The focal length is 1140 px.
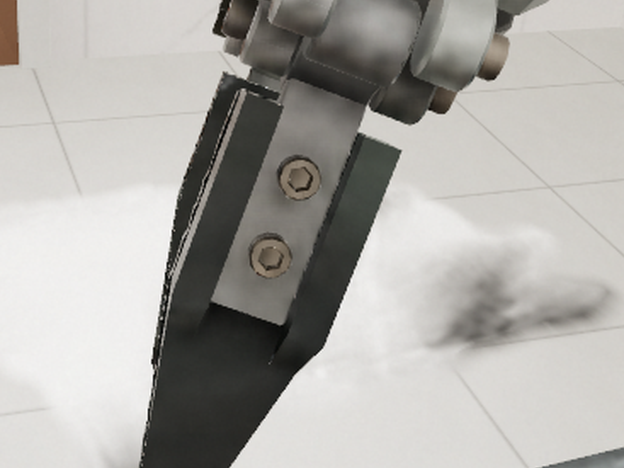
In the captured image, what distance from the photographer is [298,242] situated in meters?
0.139

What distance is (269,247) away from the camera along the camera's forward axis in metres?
0.135

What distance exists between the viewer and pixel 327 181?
0.138 metres

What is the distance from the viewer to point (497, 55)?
0.123 m

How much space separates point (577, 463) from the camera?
1.190 feet

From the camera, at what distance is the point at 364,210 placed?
0.139m

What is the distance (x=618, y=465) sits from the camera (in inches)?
14.32
